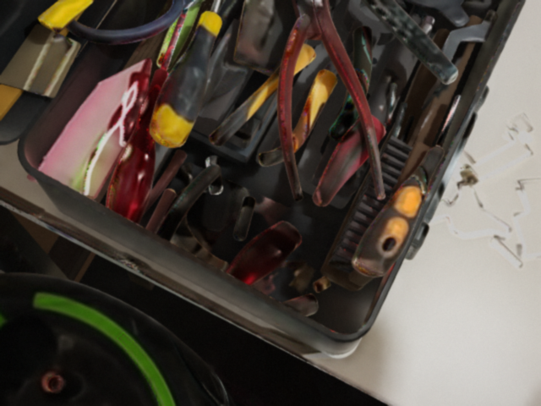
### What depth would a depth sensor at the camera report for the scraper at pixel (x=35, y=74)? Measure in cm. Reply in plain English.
That's 39.8cm.

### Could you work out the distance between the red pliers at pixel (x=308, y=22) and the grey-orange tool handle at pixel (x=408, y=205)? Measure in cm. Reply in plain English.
About 14.6cm, straight-line.

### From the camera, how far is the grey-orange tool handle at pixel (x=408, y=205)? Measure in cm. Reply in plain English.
Its depth is about 40.1cm.

